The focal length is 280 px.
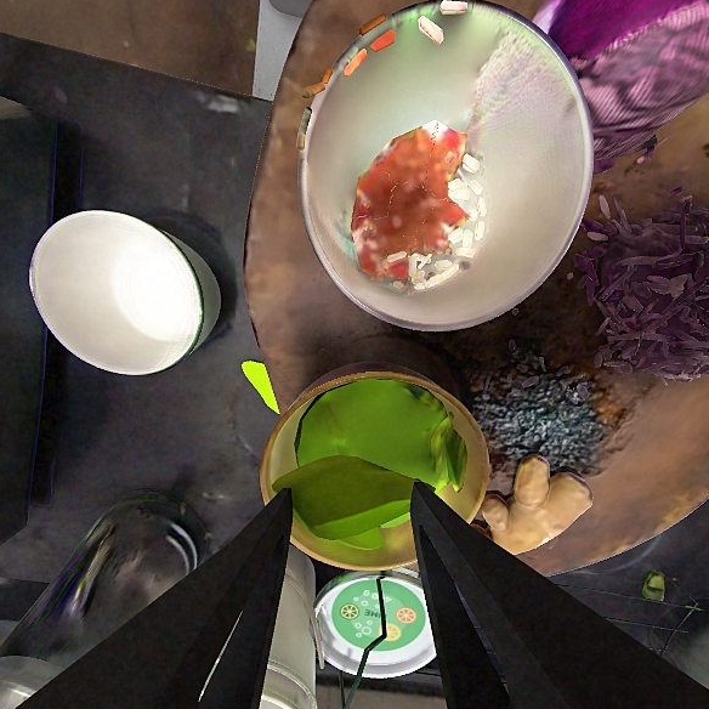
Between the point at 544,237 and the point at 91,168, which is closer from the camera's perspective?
the point at 544,237

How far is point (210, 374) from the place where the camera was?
0.270 meters

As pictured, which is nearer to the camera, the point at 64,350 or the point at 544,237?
the point at 544,237

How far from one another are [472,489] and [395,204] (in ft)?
0.511

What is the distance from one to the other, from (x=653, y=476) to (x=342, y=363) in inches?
9.87

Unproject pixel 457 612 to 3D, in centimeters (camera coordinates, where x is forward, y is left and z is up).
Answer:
(7.7, -2.9, -7.1)

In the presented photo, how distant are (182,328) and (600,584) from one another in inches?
22.06

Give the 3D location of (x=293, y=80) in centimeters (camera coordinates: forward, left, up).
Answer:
(14.3, 3.1, 14.1)

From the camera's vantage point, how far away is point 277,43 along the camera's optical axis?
0.588 meters

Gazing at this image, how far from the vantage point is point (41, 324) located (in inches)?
9.13

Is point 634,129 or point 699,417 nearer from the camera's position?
point 634,129

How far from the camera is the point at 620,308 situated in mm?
165

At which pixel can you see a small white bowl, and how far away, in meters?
[83,282], 0.215 meters

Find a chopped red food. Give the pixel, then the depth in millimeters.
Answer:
(413, 203), 142 millimeters

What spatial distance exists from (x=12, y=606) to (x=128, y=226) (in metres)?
0.442

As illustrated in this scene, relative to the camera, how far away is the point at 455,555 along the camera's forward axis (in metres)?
0.063

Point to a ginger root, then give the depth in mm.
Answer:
[533,508], 192 mm

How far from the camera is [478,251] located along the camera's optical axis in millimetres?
153

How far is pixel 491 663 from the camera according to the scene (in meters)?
0.070

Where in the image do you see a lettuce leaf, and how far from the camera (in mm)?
(325, 494), 103 mm

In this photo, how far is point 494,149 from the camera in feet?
0.438
